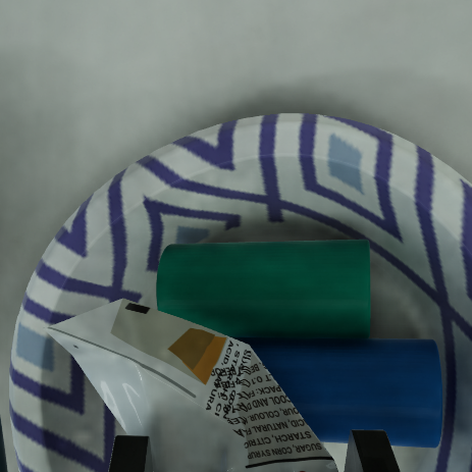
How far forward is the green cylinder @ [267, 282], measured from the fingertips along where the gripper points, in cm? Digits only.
4.2
